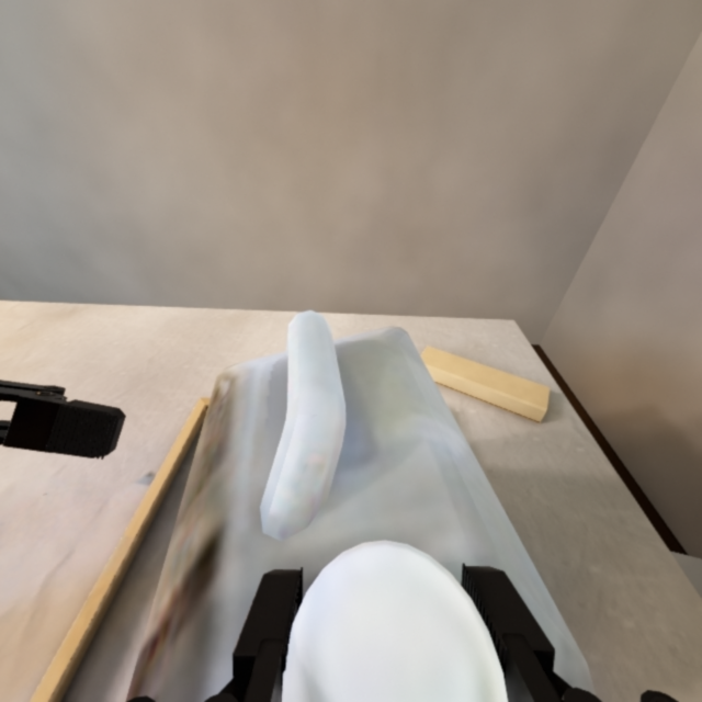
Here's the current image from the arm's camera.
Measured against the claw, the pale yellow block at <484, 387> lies right.
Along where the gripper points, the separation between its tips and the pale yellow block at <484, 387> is 32.8 cm.
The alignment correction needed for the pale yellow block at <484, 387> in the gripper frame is 17.5 cm right and 2.4 cm down.
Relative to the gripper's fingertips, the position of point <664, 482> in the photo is higher.
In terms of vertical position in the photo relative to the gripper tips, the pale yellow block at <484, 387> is further up.
